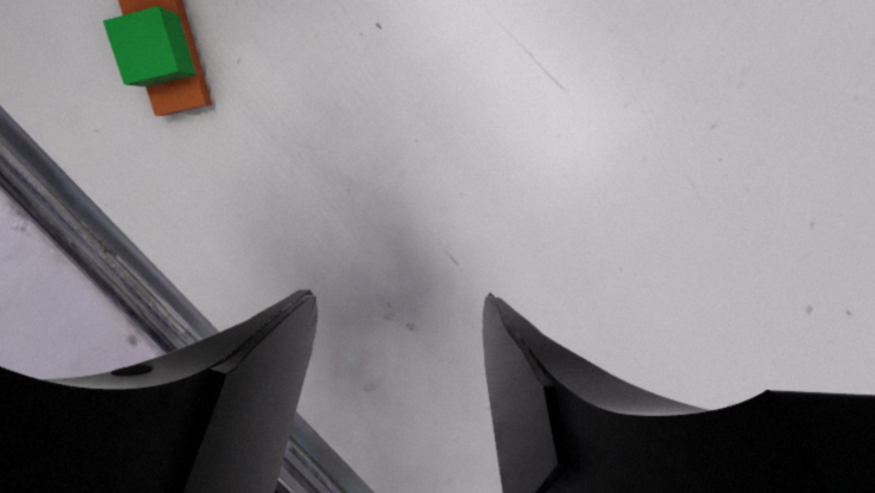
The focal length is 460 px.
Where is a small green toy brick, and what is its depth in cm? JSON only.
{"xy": [158, 47], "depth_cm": 23.7}
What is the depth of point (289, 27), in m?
0.26
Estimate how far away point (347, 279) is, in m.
0.30
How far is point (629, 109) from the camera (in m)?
0.26
